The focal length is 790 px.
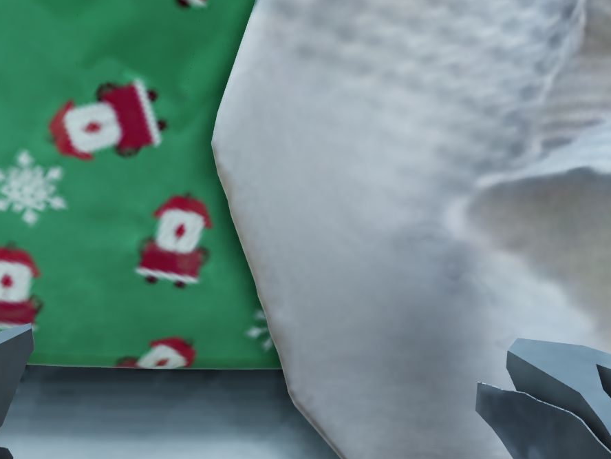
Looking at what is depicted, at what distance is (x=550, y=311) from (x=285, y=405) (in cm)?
7.6

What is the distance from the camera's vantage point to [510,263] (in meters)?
0.18

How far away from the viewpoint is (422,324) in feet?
0.60

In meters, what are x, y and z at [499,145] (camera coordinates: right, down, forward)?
(0.041, -0.018, 0.169)

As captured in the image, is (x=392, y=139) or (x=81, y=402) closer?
(x=392, y=139)

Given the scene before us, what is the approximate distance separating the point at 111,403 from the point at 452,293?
93 mm

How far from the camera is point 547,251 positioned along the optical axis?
0.18 metres

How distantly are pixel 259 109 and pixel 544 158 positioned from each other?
0.210 feet

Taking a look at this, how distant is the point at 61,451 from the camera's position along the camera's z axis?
7.62 inches

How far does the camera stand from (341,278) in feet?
0.57

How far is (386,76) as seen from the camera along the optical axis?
6.18 inches

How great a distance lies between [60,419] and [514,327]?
0.375 ft

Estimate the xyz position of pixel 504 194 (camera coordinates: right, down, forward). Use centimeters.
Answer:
(4.4, -0.8, 17.4)

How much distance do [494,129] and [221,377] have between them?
103mm

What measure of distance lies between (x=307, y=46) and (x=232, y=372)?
4.15 inches

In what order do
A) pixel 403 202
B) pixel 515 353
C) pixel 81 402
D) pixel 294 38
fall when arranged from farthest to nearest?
pixel 81 402 > pixel 403 202 > pixel 294 38 > pixel 515 353

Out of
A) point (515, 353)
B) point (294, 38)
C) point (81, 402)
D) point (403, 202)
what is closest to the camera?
point (515, 353)

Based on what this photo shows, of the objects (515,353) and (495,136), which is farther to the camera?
(495,136)

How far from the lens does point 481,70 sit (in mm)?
161

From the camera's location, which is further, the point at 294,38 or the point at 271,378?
the point at 271,378

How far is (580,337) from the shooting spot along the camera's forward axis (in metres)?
0.20

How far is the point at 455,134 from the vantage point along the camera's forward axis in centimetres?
16.6

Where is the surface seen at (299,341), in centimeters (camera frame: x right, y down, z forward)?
(-0.1, 2.5, 17.9)
